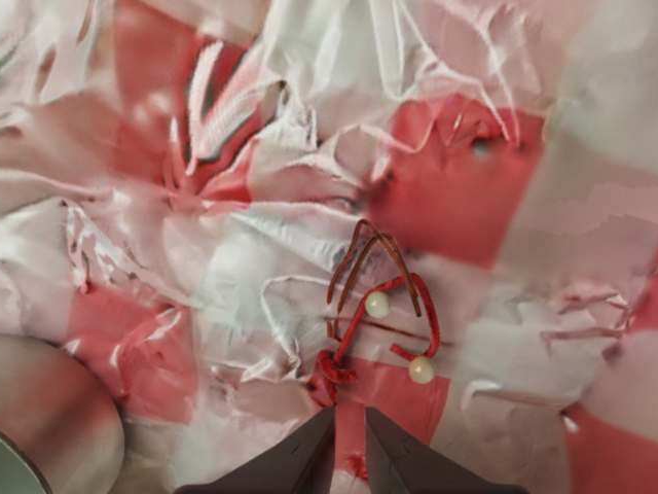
Input: What's the z-distance of the spot at (x=474, y=326) from the camera?
Output: The depth is 0.201 m.
Input: From this vantage point, how far off is the spot at (x=477, y=323)?
Output: 0.201 m.
Input: Depth reading at the spot at (x=397, y=147)?
Output: Estimated at 0.184 m.
